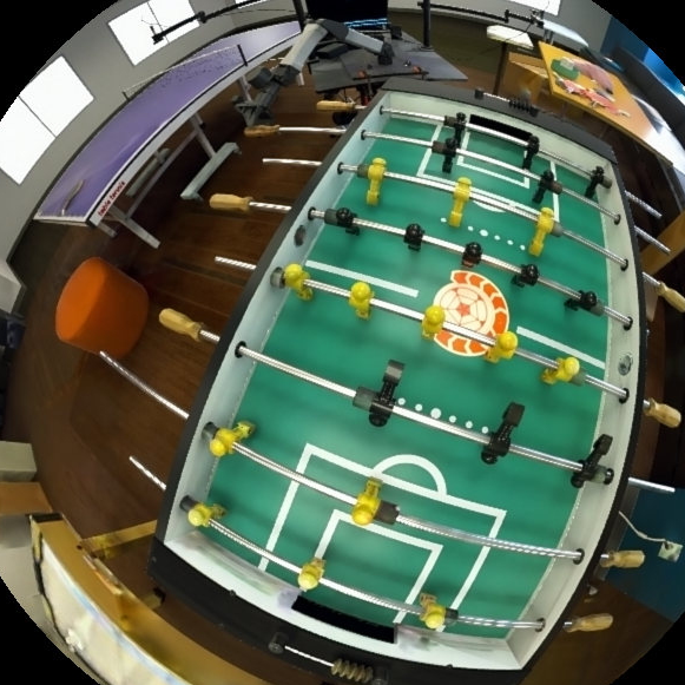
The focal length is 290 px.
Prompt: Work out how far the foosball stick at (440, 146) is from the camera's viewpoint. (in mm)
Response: 543 millimetres

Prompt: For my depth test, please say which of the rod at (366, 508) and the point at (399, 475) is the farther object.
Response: The point at (399, 475)

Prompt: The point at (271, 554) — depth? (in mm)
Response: 362 millimetres

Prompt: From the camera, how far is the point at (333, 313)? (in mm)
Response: 551 millimetres

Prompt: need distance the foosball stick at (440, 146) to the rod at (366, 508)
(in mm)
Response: 737 millimetres

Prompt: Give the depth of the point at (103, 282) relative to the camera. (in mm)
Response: 1183 millimetres

